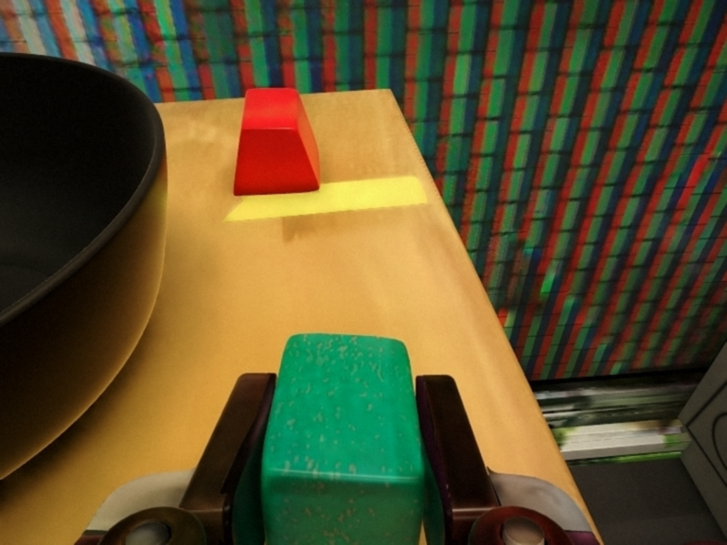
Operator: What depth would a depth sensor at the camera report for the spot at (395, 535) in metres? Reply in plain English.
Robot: Approximately 0.084 m.
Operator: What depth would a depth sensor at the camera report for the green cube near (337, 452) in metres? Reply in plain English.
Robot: Approximately 0.080 m.
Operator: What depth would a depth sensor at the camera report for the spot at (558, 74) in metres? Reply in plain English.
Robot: Approximately 0.549 m.
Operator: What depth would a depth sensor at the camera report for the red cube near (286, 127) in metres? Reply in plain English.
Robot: Approximately 0.221 m.
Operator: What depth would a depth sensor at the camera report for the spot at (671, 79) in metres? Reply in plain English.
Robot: Approximately 0.564 m.
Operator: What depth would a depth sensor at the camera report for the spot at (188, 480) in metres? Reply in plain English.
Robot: Approximately 0.075 m.
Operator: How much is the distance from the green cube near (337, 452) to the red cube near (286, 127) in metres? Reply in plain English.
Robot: Close to 0.169 m.
